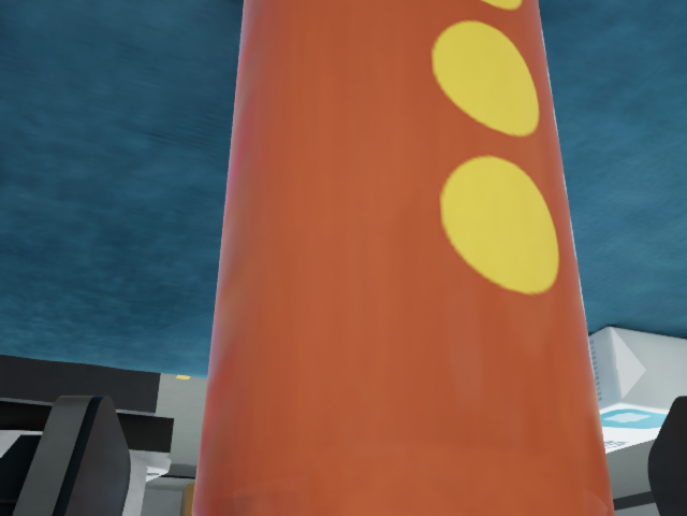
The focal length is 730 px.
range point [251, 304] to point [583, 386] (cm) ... 5
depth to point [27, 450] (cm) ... 10
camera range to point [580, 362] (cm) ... 10
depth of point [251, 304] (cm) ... 10
